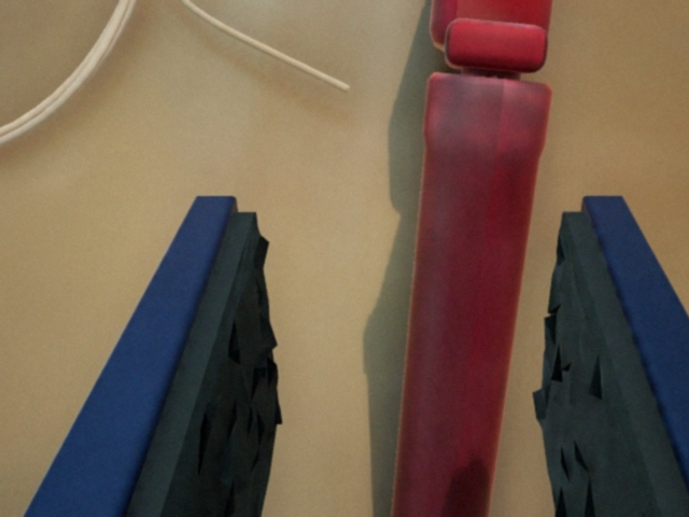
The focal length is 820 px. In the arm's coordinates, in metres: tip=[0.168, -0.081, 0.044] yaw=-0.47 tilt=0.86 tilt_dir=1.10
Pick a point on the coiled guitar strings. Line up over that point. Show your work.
Coiled guitar strings: pixel (112, 35)
Spot straight below the gripper: (408, 355)
Offset right in the image ≈ -0.050 m
Offset up in the image ≈ 0.057 m
Image right, in the arm's axes = (cos(yaw), sin(yaw)) = (cos(-0.47), sin(-0.47)) = (0.892, -0.453)
Image up, in the arm's axes = (-sin(yaw), cos(yaw)) = (0.453, 0.892)
Move = offset right × image right + offset up × image up = -0.050 × (0.892, -0.453) + 0.057 × (0.453, 0.892) = (-0.019, 0.073) m
New position = tip + move = (0.168, -0.081) + (-0.019, 0.073) = (0.149, -0.008) m
Distance to move = √((-0.019)² + 0.073²) = 0.075 m
Lined up to begin with (within 0.02 m)? 0.075 ≥ 0.02, so no
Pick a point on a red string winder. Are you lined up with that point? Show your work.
Red string winder: pixel (453, 285)
Spot straight below the gripper: (408, 355)
Offset right in the image ≈ 0.005 m
Offset up in the image ≈ 0.007 m
Image right, in the arm's axes = (cos(yaw), sin(yaw)) = (cos(-0.47), sin(-0.47)) = (0.892, -0.453)
Image up, in the arm's axes = (-sin(yaw), cos(yaw)) = (0.453, 0.892)
Move = offset right × image right + offset up × image up = 0.005 × (0.892, -0.453) + 0.007 × (0.453, 0.892) = (0.008, 0.004) m
New position = tip + move = (0.168, -0.081) + (0.008, 0.004) = (0.176, -0.077) m
Distance to move = √(0.008² + 0.004²) = 0.009 m
Lined up (within 0.02 m)? 0.009 < 0.02, so yes
